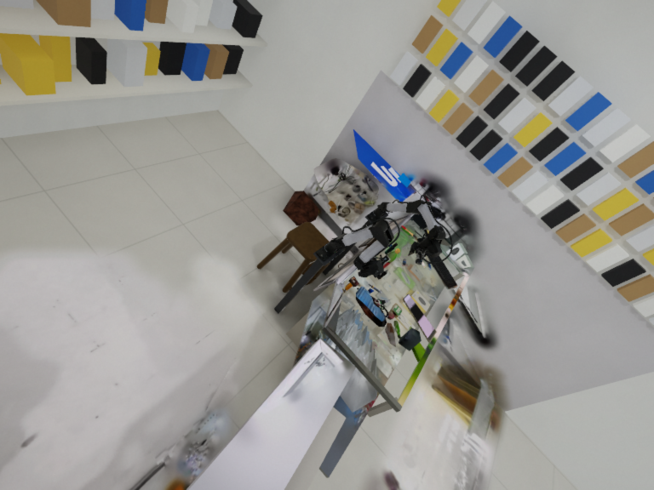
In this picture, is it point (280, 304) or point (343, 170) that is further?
point (343, 170)

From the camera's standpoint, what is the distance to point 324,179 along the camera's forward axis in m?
3.054

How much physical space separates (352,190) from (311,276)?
110.9 centimetres

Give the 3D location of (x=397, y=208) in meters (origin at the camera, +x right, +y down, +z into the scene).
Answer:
(0.463, -0.238, 2.193)

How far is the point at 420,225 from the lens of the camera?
2.550m

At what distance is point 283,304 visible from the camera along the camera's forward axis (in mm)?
2392

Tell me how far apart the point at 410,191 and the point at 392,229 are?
0.357m

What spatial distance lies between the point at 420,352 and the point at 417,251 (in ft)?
1.894

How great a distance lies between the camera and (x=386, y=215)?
2462 mm

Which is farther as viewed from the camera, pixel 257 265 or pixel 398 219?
pixel 398 219

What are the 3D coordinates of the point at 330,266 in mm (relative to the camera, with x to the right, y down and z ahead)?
(33, 186, 2844)

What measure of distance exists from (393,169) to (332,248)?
113.7 centimetres

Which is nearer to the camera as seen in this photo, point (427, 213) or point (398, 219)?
point (427, 213)

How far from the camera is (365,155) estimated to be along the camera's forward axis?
2597 millimetres

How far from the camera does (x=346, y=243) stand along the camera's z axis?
182.0 cm

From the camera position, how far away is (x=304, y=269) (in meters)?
2.406

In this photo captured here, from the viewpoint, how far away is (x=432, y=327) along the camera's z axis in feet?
6.562
